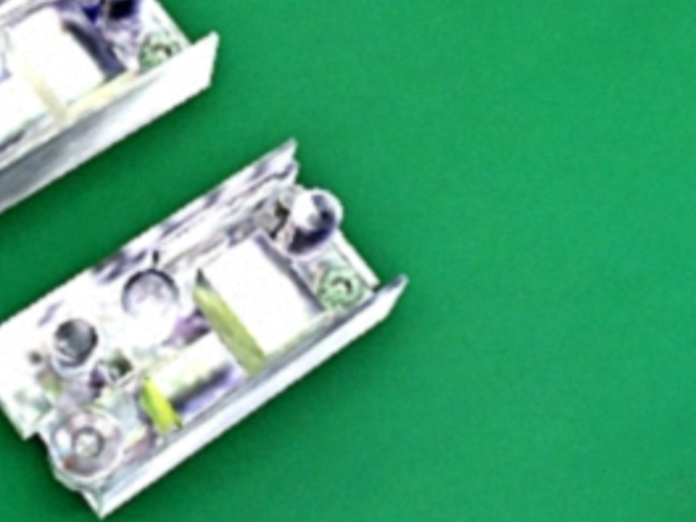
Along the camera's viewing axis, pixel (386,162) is 47.4 cm out.
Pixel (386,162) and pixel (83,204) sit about 9.1 cm from each other.
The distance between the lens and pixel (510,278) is 46.7 cm.
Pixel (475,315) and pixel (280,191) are 6.7 cm apart.
